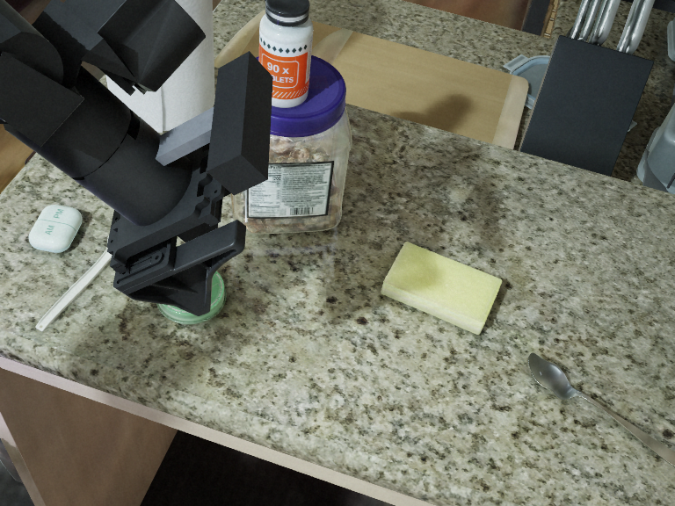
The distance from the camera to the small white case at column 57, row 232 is 843 millimetres.
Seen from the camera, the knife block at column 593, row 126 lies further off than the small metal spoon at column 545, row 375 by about 253 millimetres.
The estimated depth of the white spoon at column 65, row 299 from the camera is 810 millimetres.
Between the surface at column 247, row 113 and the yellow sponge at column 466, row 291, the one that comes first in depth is the surface at column 247, row 113.
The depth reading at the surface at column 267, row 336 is 808 millimetres.
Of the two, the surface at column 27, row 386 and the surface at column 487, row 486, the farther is the surface at column 27, row 386.
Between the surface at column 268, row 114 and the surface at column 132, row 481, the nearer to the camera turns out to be the surface at column 268, row 114.
